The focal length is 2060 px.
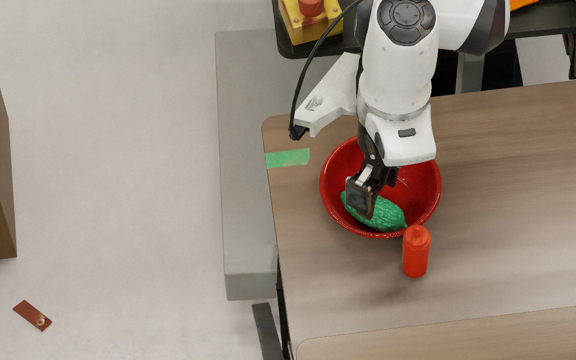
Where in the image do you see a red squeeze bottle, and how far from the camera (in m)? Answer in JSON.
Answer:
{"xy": [413, 247], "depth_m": 2.598}

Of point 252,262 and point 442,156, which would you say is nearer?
point 442,156

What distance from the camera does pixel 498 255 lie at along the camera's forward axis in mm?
2687

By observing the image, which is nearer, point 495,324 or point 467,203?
point 495,324

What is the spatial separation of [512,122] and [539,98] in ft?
0.178

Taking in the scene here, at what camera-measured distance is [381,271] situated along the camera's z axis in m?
2.679

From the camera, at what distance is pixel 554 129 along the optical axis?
2.778 metres

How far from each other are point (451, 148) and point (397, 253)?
17.6 centimetres

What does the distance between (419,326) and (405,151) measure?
21.8cm

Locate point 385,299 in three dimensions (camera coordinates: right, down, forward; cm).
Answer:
(12.6, 15.5, 265.9)

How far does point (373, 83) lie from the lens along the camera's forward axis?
2.427 metres

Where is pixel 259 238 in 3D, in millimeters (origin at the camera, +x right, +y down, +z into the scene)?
(-45, 94, 3271)

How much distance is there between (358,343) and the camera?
2487mm

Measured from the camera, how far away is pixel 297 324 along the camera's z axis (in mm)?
2645

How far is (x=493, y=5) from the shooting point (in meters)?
2.441

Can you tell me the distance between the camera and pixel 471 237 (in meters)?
2.700

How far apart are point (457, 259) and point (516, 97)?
0.862 ft
